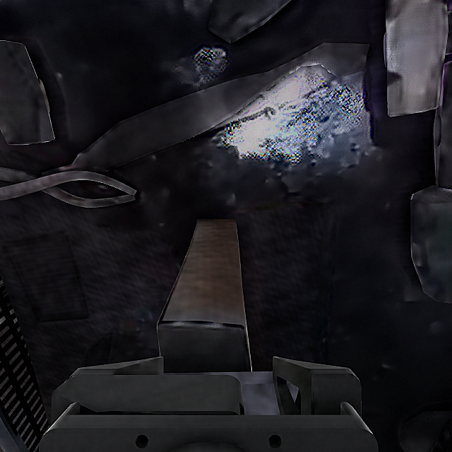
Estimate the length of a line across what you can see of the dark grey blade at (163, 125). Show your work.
True span: about 47.9 cm
Edges: (41, 174), (369, 45)
Apparent span = sqrt((369 - 41)^2 + (174 - 45)^2) = 352 px
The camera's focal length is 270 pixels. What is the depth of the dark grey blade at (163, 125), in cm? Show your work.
Depth = focal length * true span / apparent span = 270 * 47.9 / 352 = 36.7 cm
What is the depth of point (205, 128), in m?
0.376
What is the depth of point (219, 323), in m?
0.192
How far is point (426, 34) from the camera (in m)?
0.288
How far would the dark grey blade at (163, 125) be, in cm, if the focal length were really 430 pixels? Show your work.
Depth = focal length * true span / apparent span = 430 * 47.9 / 352 = 58.5 cm
